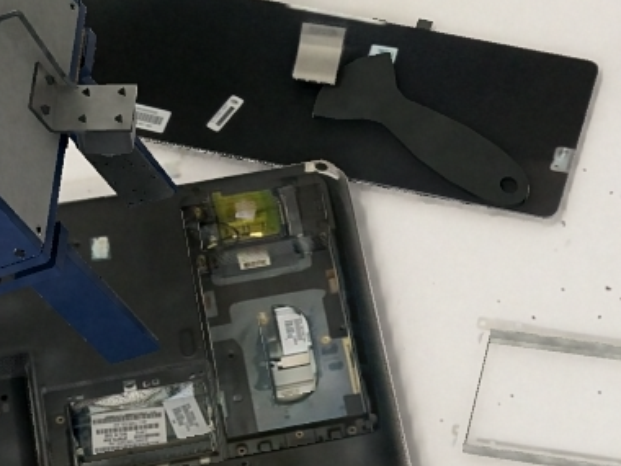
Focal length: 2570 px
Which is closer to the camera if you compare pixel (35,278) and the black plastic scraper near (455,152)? Pixel (35,278).
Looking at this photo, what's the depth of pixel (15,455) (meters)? 1.240 m.
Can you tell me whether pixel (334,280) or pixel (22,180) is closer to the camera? Pixel (22,180).
